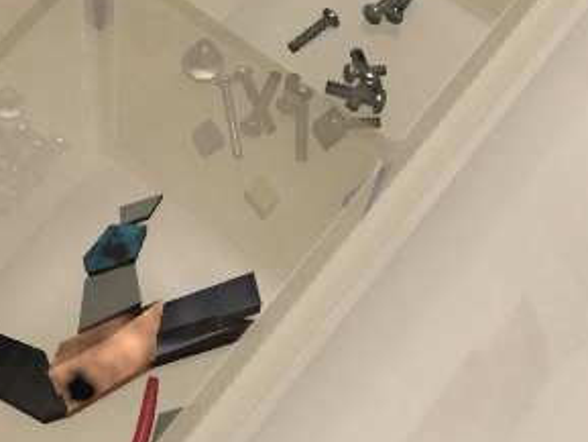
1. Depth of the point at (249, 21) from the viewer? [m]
0.260
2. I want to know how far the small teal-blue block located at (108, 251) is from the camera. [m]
0.238
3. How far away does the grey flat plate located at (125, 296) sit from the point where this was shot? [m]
0.235
